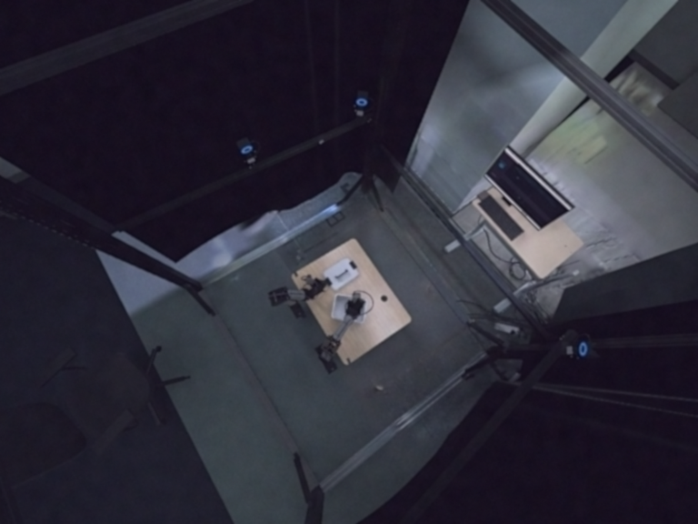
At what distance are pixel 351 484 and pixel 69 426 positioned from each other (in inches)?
80.63

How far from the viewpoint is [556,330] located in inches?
98.01

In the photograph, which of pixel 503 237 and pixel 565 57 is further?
pixel 503 237

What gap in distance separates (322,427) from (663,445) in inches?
83.60

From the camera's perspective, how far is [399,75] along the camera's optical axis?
2.120 metres

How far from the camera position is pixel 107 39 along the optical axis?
37.94 inches

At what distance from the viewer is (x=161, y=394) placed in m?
2.568

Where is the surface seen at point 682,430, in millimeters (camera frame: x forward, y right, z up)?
(1178, 1330, -673)

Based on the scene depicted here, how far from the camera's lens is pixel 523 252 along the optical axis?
7.585ft

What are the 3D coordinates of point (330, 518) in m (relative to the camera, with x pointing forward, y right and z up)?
(2.338, -0.148, -2.028)

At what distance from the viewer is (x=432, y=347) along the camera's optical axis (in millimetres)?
2766

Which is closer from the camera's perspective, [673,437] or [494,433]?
[673,437]

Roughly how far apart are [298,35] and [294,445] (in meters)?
2.882

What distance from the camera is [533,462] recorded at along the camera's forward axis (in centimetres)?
159.0

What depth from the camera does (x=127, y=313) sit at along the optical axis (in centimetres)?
276.7

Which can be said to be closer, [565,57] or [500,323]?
[565,57]

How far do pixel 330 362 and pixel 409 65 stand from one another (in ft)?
7.024
